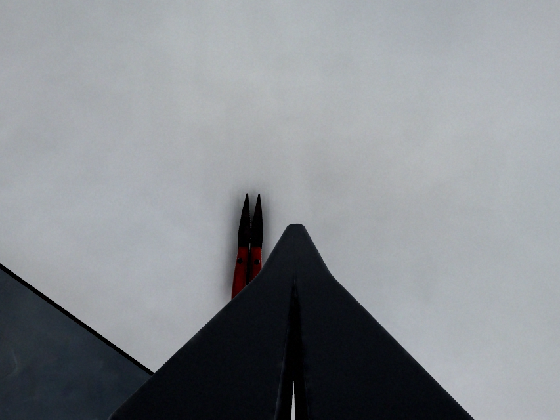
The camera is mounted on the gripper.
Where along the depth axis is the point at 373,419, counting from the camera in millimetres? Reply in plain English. Estimated at 45 millimeters.
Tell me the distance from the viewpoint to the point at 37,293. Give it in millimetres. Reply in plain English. Somewhere near 231 millimeters.
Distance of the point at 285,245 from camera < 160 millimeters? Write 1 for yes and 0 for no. 1
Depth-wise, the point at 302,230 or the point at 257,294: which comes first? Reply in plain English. Closer: the point at 257,294
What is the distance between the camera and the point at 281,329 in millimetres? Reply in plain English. It's about 63 millimeters away.
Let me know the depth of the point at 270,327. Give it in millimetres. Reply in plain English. It's about 63 millimeters away.
